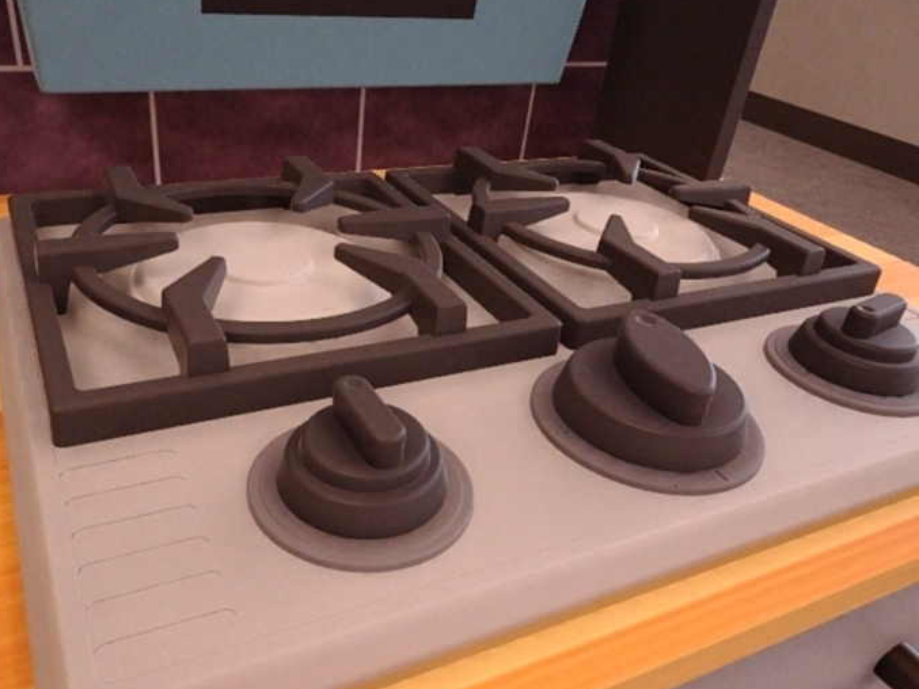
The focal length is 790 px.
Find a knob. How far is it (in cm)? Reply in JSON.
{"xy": [364, 444], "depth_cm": 15.5}
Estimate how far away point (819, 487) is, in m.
0.188
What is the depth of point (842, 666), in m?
0.223
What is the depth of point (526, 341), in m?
0.220
